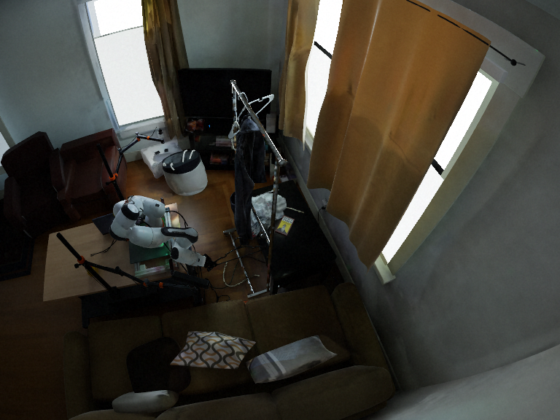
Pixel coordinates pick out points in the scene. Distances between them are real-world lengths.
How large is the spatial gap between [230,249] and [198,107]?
1.580 meters

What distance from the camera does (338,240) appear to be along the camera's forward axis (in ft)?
8.757

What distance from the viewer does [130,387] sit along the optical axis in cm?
155.1

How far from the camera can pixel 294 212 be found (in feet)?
8.431

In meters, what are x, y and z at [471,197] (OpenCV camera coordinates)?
(0.866, -0.058, 1.119)

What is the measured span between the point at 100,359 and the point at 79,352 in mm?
171

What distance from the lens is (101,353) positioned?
165.9 centimetres

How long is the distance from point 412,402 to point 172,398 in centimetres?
143.8

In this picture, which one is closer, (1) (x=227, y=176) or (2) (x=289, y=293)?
(2) (x=289, y=293)

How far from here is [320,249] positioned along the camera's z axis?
2.354 meters

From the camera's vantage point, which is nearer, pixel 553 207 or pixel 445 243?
pixel 553 207

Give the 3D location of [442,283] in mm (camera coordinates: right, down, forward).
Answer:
(897, 405, 1401)

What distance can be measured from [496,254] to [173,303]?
245.3cm

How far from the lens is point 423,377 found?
64.39 inches

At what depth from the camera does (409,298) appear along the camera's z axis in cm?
172.7

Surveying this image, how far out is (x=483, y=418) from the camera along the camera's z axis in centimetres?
58.4

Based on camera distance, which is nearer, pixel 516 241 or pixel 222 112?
pixel 516 241

